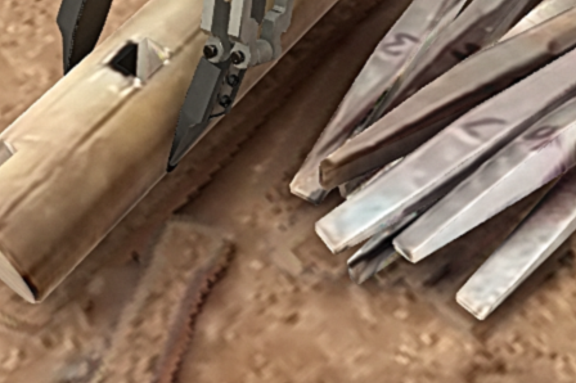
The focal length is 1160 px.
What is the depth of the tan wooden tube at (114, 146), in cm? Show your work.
Real size ~ 6.0 cm
Endpoints: (57, 82), (151, 187)
Apparent size = sqrt((151 - 57)**2 + (187 - 82)**2) = 141 px
Distance = focal length * real size / apparent size = 1160 * 6.0 / 141 = 49.4 cm
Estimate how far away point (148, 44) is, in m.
0.503
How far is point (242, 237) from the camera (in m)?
0.507
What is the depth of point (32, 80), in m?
0.571
